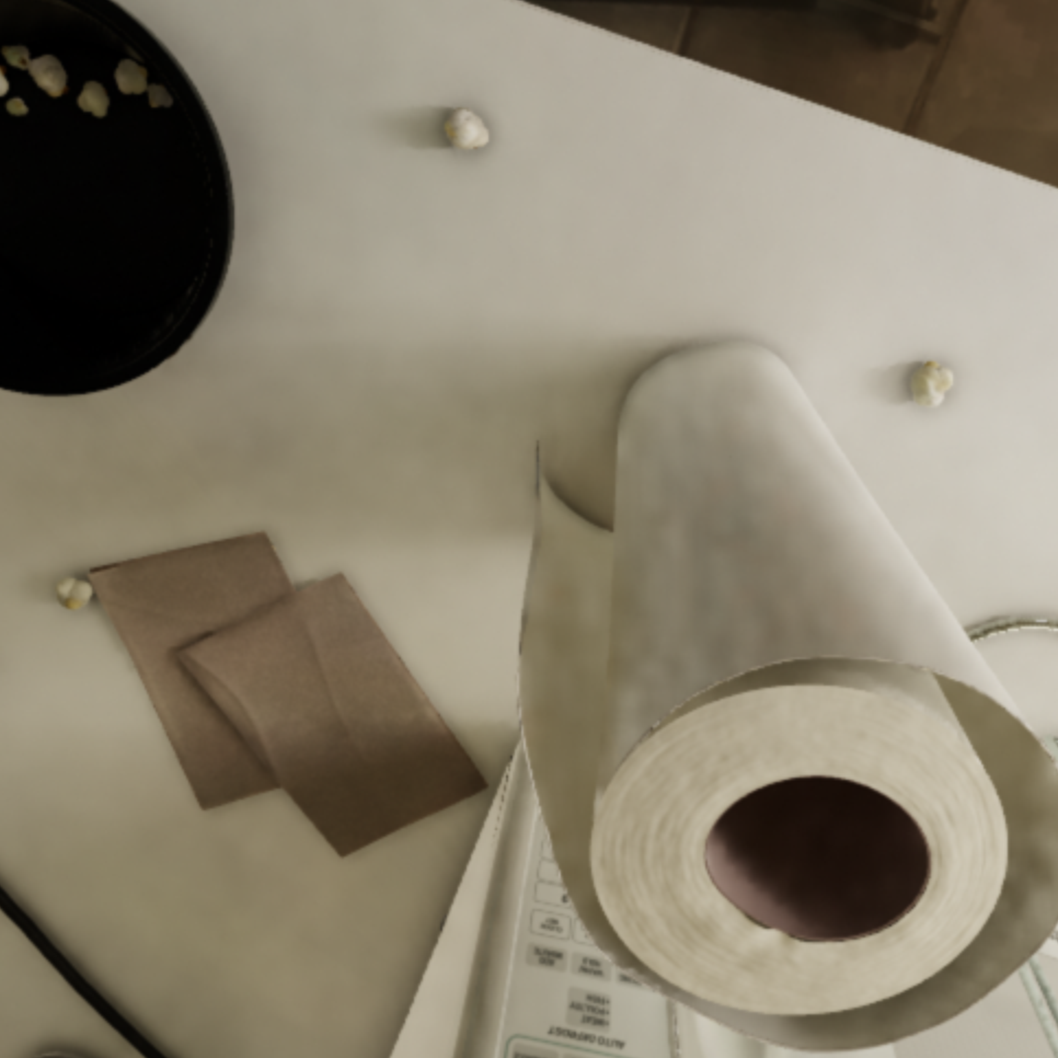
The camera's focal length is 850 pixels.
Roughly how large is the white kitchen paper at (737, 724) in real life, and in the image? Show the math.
Physical span ≈ 16.6 cm
Edge pixels: (604, 530), (941, 1024)
Span in pixels = sqrt((941 - 604)^2 + (1024 - 530)^2) = 598 px
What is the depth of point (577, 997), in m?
0.336
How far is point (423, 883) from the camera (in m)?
0.534
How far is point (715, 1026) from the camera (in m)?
0.342
